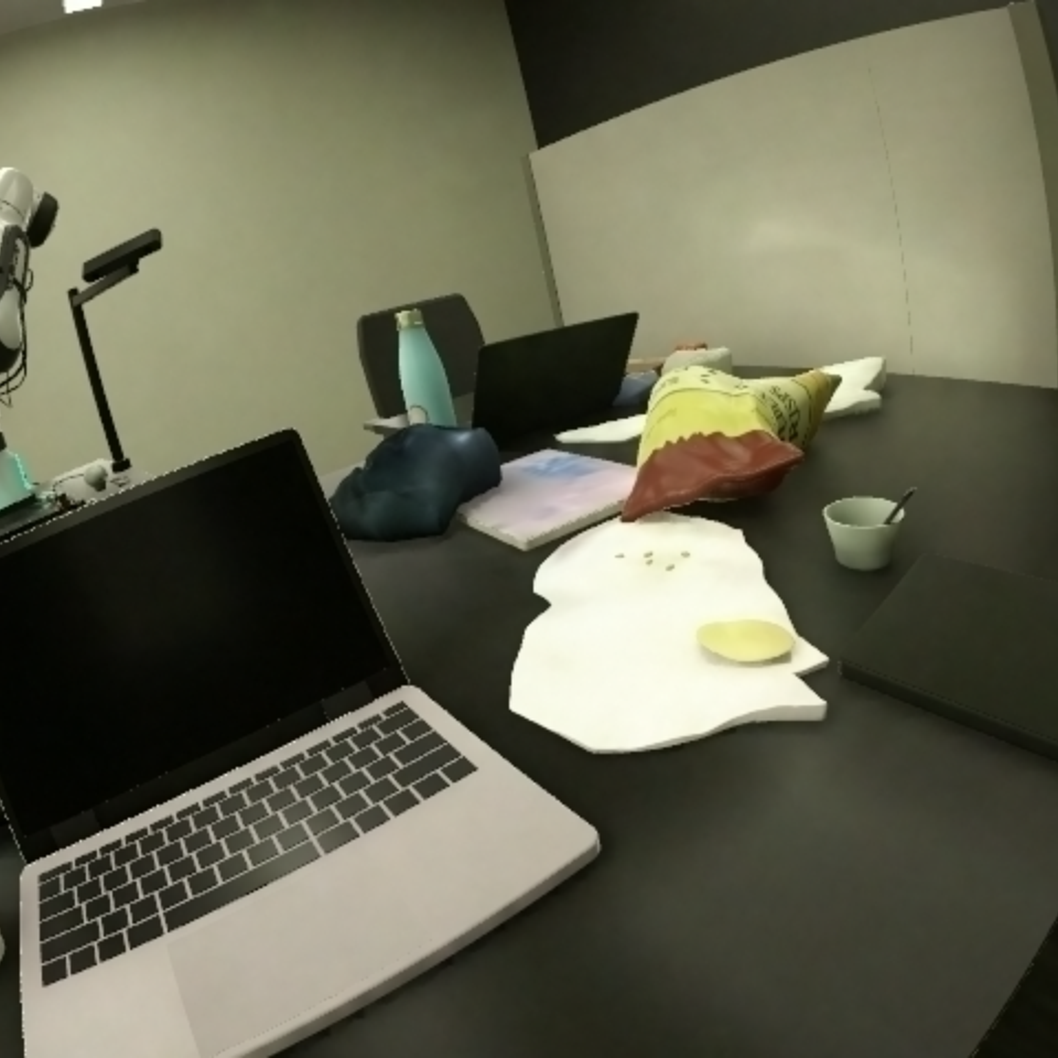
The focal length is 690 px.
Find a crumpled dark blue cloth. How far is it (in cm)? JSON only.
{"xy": [424, 486], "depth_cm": 78.3}
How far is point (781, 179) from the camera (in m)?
1.145
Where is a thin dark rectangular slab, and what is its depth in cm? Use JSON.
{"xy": [1034, 666], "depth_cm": 31.7}
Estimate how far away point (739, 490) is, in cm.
64.8
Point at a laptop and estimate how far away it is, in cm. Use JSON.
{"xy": [556, 360], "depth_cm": 108.5}
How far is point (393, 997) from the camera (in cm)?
24.5
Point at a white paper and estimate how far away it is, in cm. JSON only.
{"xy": [598, 638], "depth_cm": 49.9}
